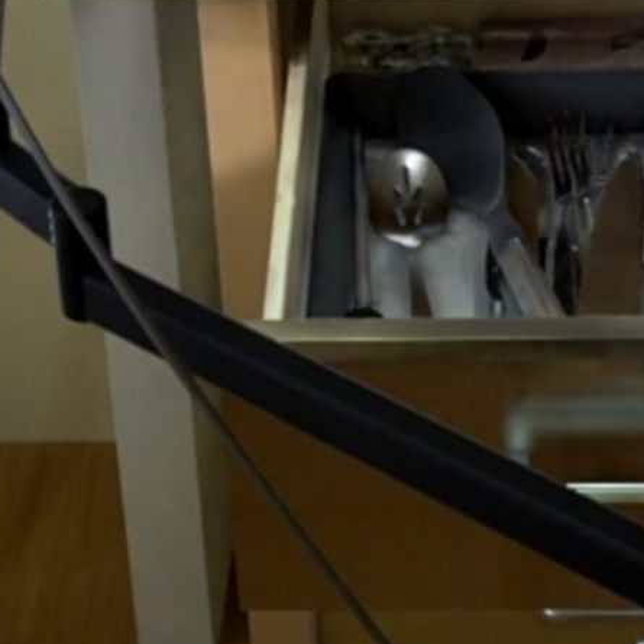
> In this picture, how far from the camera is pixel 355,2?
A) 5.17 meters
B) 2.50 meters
B
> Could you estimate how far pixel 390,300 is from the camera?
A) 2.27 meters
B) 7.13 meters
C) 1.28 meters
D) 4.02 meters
A
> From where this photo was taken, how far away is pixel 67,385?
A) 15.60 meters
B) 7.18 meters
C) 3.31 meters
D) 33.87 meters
C
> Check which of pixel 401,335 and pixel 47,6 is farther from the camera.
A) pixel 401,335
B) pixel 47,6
B
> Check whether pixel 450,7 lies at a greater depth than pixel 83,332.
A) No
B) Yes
A
